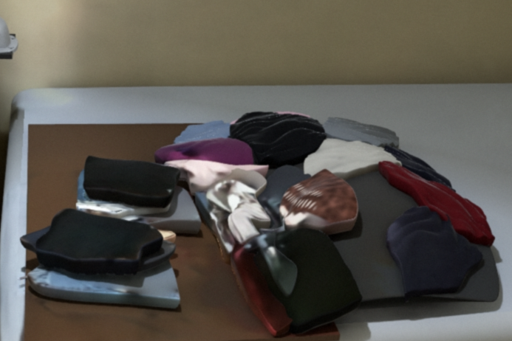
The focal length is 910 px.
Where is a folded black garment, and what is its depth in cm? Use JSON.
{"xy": [125, 255], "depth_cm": 182.9}
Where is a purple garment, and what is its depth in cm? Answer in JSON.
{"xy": [196, 148], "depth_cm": 224.0}
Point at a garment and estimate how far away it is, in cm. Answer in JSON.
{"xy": [425, 243], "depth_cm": 196.6}
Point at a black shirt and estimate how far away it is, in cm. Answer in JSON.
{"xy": [319, 279], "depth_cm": 184.6}
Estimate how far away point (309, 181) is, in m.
2.133
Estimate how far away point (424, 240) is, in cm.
196.7
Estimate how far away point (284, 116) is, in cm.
243.5
